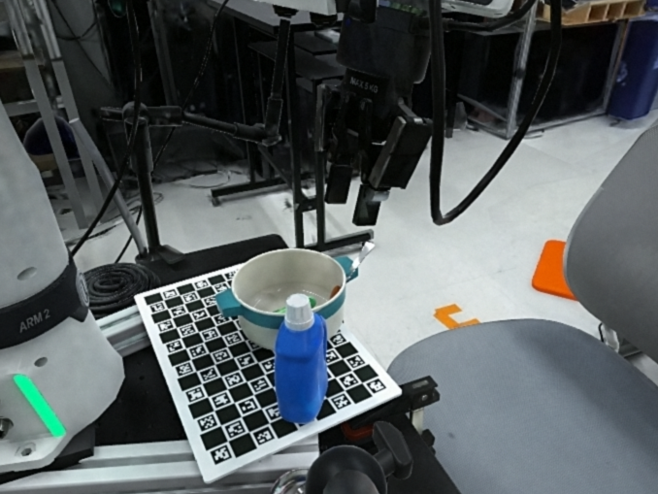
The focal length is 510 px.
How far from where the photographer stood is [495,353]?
0.948 metres

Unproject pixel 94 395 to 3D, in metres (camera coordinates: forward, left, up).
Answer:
(0.476, 0.217, -0.138)

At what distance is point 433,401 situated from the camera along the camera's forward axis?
53.4 cm

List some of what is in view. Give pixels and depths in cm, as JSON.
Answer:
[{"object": "blue bottle", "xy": [300, 374], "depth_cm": 43.1}]

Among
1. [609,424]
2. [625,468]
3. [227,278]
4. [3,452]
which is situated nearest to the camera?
[3,452]

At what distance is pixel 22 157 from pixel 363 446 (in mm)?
385

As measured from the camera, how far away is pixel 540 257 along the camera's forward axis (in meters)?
2.208

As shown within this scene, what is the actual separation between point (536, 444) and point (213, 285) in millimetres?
548

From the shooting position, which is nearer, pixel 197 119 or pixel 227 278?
pixel 227 278

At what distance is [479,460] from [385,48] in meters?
0.617

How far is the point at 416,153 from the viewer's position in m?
0.406

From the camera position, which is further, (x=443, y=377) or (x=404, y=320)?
(x=404, y=320)

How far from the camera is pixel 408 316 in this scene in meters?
1.911

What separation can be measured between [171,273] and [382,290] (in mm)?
1347

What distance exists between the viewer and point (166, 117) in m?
0.754

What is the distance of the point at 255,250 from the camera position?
0.846m

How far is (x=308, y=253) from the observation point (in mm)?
617

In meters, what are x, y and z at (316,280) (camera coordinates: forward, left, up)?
(0.631, 0.015, -0.043)
